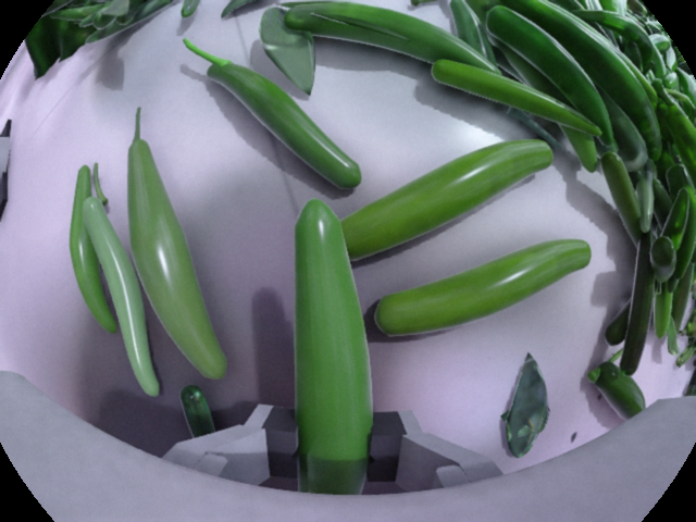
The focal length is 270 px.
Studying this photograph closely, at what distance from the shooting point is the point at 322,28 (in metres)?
0.099

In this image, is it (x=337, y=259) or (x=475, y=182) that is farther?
(x=475, y=182)

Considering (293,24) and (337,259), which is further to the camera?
(293,24)

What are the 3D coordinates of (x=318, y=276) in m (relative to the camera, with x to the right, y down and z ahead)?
(-0.007, 0.004, 0.060)

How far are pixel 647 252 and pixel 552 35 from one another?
13.2 centimetres

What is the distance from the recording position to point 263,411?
2.73 inches

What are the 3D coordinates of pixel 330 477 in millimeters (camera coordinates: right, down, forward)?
(-5, 59, 57)

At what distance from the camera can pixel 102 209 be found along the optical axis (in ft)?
0.334

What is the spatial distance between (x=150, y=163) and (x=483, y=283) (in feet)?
0.519

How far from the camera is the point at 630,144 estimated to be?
0.277 ft

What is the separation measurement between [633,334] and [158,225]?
9.77 inches

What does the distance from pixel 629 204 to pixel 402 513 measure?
17.4cm

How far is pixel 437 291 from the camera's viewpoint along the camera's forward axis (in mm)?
95

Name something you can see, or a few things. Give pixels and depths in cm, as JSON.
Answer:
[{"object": "slim green chili", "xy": [333, 411], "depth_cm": 5.8}]

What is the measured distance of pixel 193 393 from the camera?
0.349 ft

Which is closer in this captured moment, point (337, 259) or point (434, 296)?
point (337, 259)

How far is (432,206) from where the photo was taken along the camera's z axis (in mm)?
90

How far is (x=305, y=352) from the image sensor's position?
0.061 meters
